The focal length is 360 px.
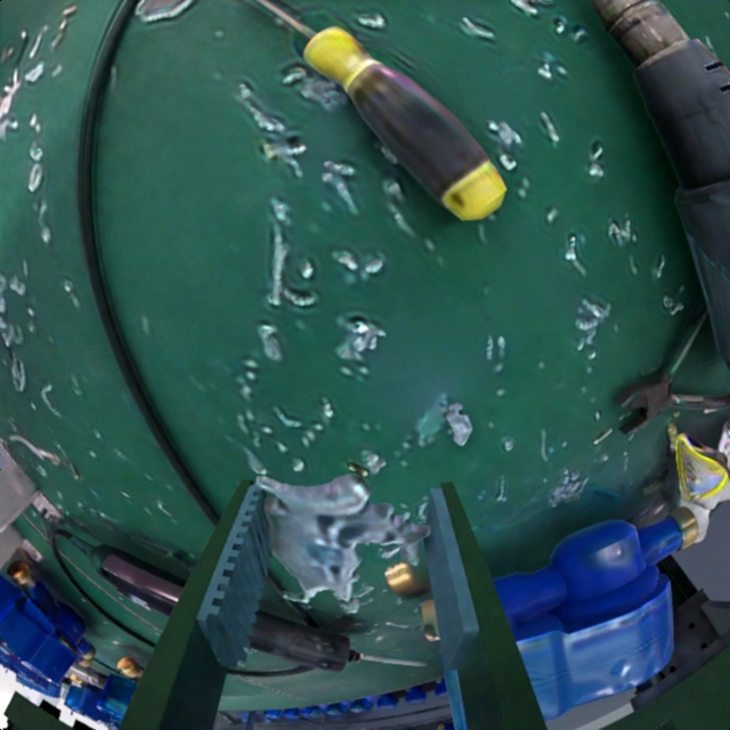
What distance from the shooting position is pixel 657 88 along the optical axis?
8.2 centimetres

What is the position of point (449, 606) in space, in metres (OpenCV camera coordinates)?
(0.018, 0.052, 0.063)

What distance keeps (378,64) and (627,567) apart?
26.4cm

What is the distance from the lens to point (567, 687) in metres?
0.110

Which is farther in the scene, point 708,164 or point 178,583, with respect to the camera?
point 178,583

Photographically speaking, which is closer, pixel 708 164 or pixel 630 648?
pixel 708 164

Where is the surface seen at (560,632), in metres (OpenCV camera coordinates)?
(0.100, 0.137, 0.126)

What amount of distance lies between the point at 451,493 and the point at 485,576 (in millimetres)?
29

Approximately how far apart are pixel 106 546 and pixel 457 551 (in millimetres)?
258

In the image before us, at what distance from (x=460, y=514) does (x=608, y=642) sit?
0.493 feet

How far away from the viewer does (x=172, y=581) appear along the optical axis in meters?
0.191

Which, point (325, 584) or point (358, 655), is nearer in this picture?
point (325, 584)

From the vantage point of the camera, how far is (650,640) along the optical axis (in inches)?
4.06

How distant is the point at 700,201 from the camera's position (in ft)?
0.300

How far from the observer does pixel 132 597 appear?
175mm

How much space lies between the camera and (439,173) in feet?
0.352

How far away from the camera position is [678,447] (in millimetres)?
157
